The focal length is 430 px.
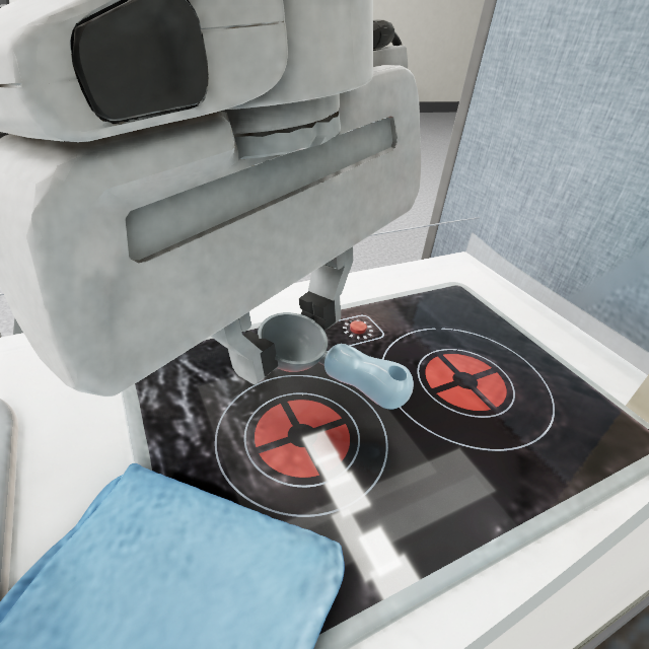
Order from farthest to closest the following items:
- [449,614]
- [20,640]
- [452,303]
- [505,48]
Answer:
[505,48] > [452,303] > [449,614] > [20,640]

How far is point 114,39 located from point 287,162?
7.8 cm

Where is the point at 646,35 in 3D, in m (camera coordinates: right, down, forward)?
(0.245, -0.219, 0.326)

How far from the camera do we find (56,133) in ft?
0.29

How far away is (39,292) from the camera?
0.11m

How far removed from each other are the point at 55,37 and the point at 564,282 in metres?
0.45

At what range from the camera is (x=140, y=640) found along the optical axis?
0.477 ft

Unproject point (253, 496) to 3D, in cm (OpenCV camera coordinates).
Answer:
(-3.3, 8.0, 19.9)

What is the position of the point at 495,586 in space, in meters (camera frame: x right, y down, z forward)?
(0.072, 0.110, 0.180)

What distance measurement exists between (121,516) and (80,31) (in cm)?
17.0

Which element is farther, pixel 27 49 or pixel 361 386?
pixel 361 386

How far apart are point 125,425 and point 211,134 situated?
17.1 cm

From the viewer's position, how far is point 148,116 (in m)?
0.10

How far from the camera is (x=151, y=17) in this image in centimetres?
9.4

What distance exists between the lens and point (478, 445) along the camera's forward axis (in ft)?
0.77

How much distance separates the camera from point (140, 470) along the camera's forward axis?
0.20m

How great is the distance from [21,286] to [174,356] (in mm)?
50

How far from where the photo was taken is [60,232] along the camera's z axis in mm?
102

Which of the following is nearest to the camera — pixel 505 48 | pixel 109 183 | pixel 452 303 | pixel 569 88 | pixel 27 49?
pixel 27 49

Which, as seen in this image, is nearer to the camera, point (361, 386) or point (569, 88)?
point (361, 386)

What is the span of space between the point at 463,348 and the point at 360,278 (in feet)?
0.37

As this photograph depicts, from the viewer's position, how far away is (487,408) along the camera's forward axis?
0.840ft
